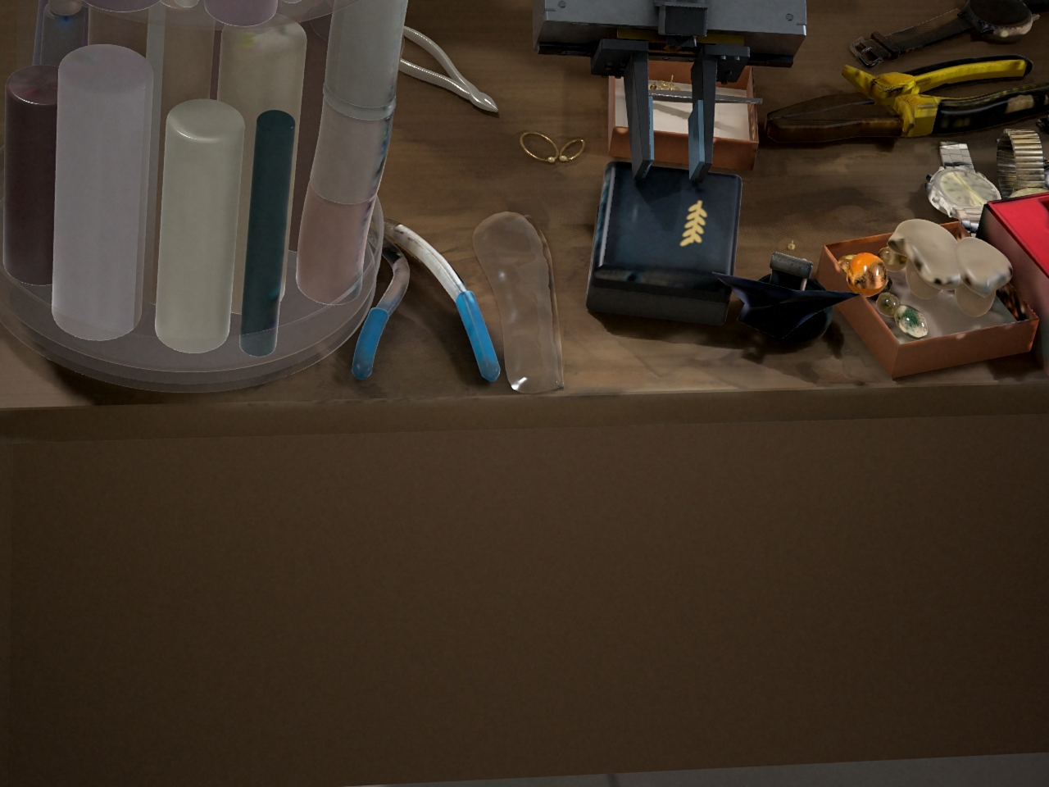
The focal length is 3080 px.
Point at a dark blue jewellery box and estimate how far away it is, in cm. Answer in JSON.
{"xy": [670, 245], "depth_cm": 173.0}
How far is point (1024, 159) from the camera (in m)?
1.863
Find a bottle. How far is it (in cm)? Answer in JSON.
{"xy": [367, 41], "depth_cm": 158.2}
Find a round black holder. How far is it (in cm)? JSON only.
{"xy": [792, 306], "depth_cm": 171.4}
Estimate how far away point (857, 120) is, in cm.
188.9
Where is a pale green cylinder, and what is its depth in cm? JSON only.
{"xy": [204, 220], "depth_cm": 158.8}
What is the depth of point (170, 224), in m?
1.596
